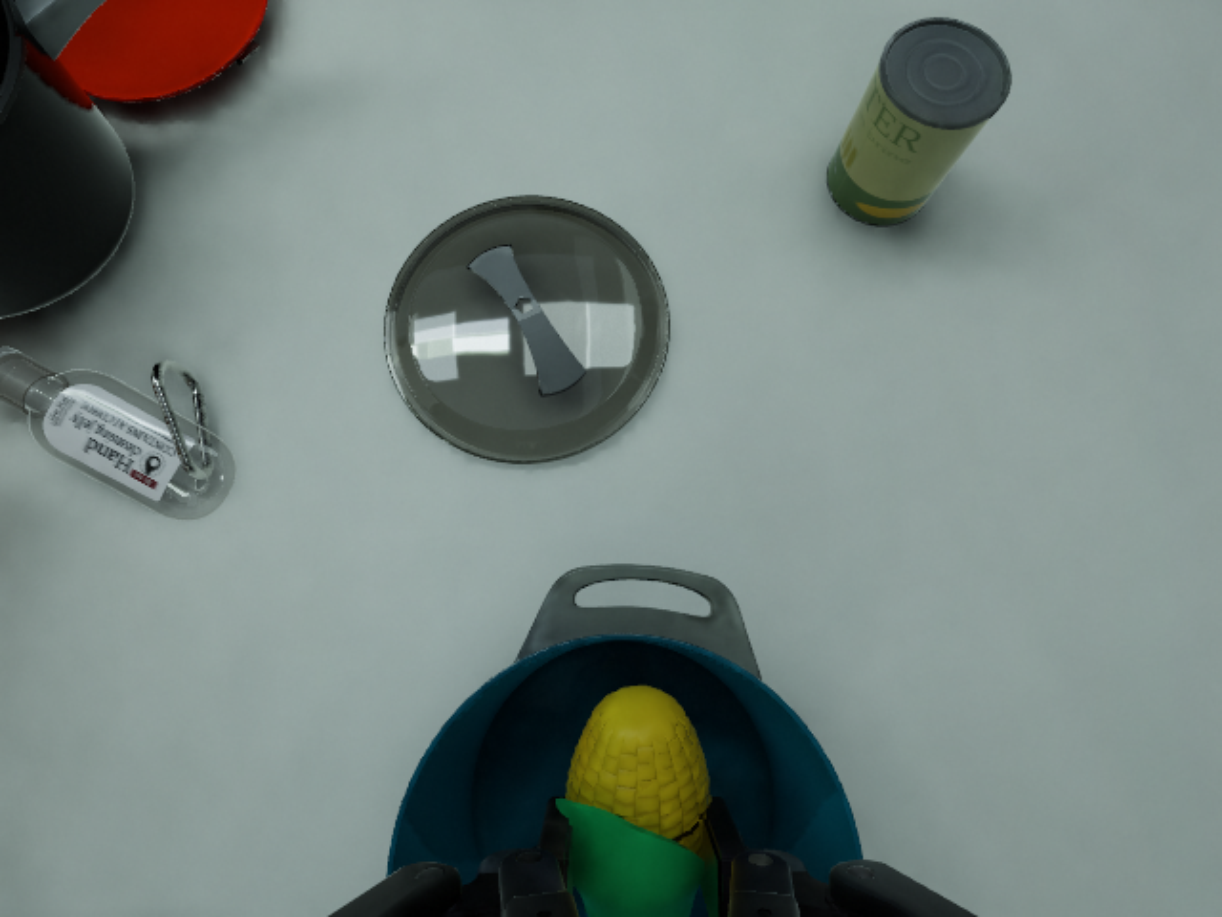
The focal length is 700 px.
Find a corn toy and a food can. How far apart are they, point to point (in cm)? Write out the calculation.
Corn toy: at (661, 776), depth ≈ 16.2 cm
Food can: at (894, 140), depth ≈ 24.5 cm
Difference in the image plane ≈ 20.4 cm
Depth difference = 24.5 − 16.2 = 8.3 cm
Distance = √(difference in the image plane² + depth difference²) = √(20.4² + 8.3²) = 22.0 cm
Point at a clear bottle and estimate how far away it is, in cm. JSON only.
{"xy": [81, 423], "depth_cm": 25.2}
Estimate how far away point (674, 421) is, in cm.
27.4
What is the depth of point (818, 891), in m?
0.139
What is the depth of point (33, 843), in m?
0.241
